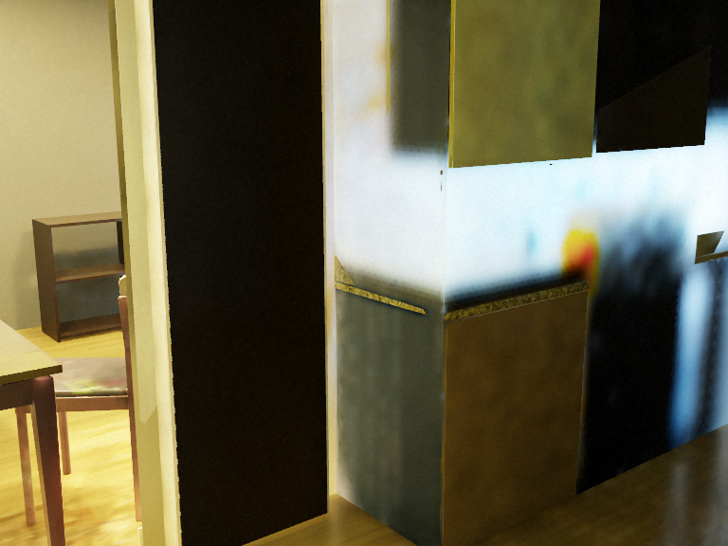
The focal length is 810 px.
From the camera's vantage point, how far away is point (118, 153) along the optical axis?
2537 mm

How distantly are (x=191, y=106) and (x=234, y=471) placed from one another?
1.279 metres

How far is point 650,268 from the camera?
3383mm

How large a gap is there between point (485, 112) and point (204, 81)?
910 millimetres

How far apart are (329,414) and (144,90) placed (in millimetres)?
1462

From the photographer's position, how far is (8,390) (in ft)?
8.406

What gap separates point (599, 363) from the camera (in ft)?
10.713

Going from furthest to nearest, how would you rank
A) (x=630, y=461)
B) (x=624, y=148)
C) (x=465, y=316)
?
(x=630, y=461) → (x=624, y=148) → (x=465, y=316)

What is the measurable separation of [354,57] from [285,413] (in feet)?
4.314

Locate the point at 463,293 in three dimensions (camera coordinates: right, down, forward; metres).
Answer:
(0.332, 0.068, 2.704)

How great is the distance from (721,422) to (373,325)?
209.3 cm

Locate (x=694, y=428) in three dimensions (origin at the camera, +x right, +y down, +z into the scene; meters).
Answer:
(1.575, 0.743, 3.842)

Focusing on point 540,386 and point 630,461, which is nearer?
point 540,386

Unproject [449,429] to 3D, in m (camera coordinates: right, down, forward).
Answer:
(0.294, 0.538, 2.767)

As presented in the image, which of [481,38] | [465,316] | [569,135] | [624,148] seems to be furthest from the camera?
[624,148]

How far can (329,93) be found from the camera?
2.988 m

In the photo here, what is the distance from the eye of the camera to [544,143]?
2.832 metres

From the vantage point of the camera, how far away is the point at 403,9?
262.8 centimetres

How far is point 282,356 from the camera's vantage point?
114.93 inches

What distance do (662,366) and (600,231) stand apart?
83.0 cm

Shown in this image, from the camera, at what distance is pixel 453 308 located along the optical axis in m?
2.688

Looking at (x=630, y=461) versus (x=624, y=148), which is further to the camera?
(x=630, y=461)

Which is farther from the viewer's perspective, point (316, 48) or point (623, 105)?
point (623, 105)
